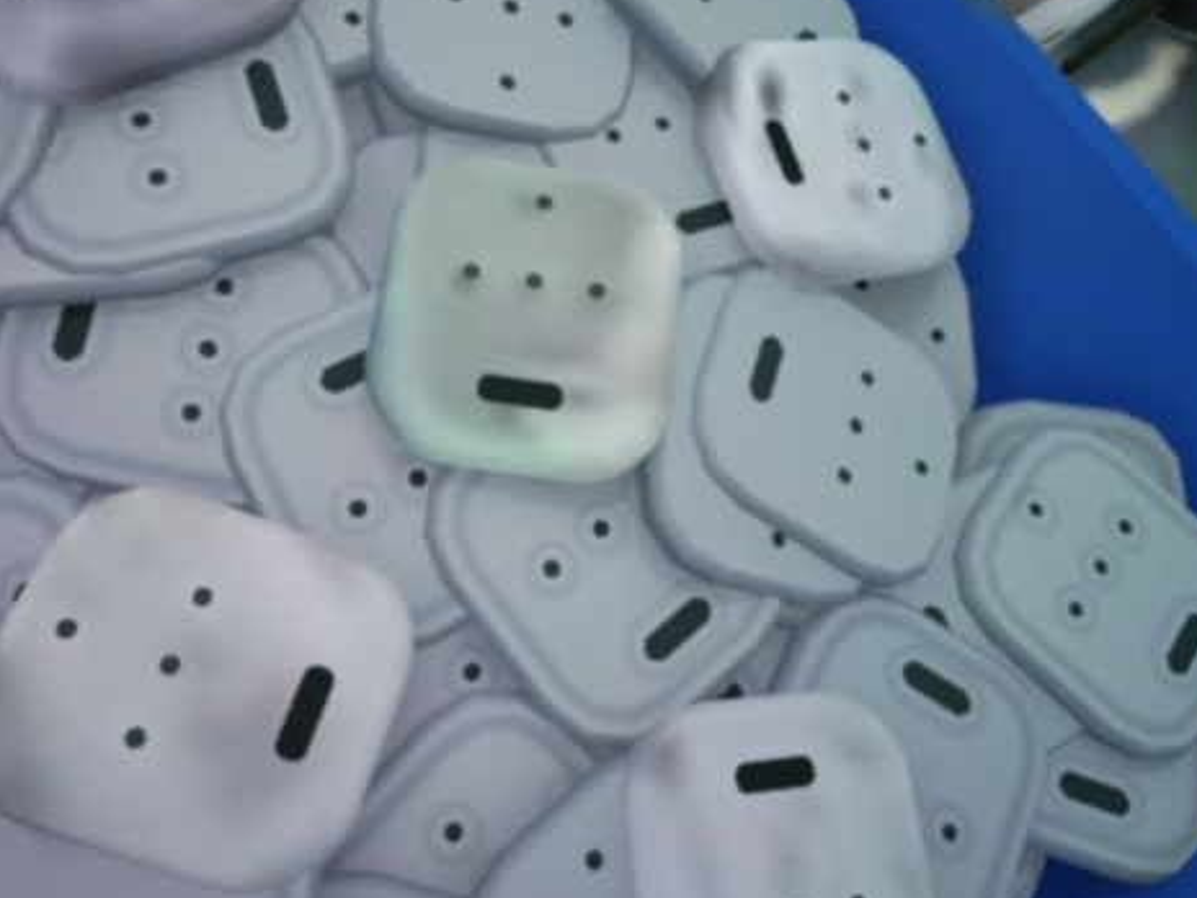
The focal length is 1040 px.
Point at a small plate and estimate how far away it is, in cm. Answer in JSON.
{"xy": [499, 341], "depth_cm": 10.8}
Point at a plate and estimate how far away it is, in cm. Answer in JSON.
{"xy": [233, 710], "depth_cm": 9.5}
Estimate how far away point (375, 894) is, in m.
0.097
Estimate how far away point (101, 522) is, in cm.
10.0
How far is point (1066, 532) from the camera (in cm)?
12.3
